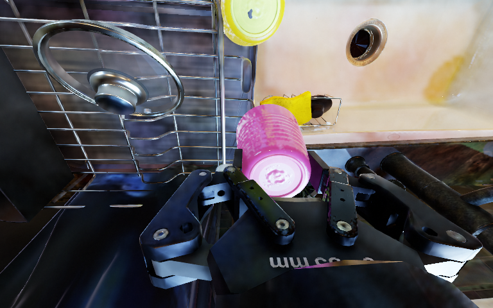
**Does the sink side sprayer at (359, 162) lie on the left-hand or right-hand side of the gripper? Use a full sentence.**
For alignment with the sink side sprayer at (359, 162), the direction of travel is right.

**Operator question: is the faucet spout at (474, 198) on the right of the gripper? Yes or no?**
yes

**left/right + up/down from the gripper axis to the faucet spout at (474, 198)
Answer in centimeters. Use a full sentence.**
To center the faucet spout at (474, 198) on the tool axis, the gripper moves 34.6 centimeters right and 11.2 centimeters down.

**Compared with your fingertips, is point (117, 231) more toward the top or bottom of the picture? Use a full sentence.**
Point (117, 231) is nearer the bottom of the picture than the fingertips.

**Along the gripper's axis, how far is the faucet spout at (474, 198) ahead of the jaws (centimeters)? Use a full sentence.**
The forward offset of the faucet spout at (474, 198) from the gripper's fingertips along the approach axis is 7.0 centimeters.

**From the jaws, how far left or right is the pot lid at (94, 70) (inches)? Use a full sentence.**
Compared with the fingertips, the pot lid at (94, 70) sits off to the side by 7.6 inches left.

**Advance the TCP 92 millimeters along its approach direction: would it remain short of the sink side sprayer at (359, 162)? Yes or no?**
yes

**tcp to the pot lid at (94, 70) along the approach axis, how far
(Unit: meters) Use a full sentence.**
Ignoring sideways offset, the pot lid at (94, 70) is ahead of the fingertips along the tool axis by 0.069 meters.

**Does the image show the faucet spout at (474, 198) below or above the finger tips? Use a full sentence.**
The faucet spout at (474, 198) appears below the finger tips in the image.

